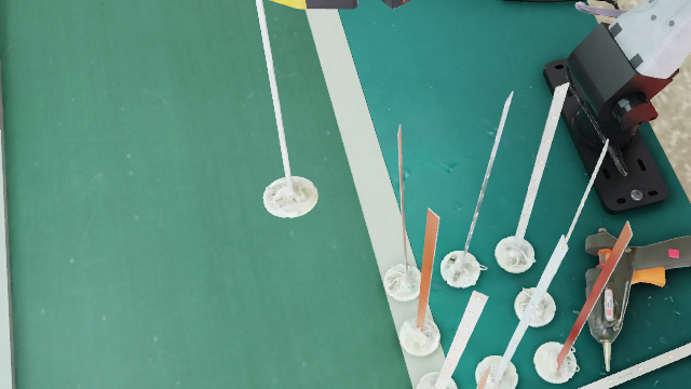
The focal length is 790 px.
Query: Do you think the led strip at (289, 200) or pixel (637, 214) is closer to the camera?
Result: The led strip at (289, 200).
Query: Find the distance between pixel (12, 12) and the led strip at (289, 200). Use mm.
Result: Around 627 millimeters.
Query: Give the depth of pixel (104, 9) relative to the camera. Use mm.
Result: Around 1010 millimeters.
Query: Depth to pixel (125, 116), please. Use mm.
Result: Around 932 millimeters.
Query: Is the distance from the camera to pixel (12, 12) greater than the distance to pixel (310, 304)?
Result: Yep.
Query: In this photo, does pixel (348, 295) lie less than 1800 millimeters from the point the shot was taken from?
Result: Yep.
Query: How far away from the viewer does pixel (517, 184) sit, in mm?
Result: Around 861 millimeters.
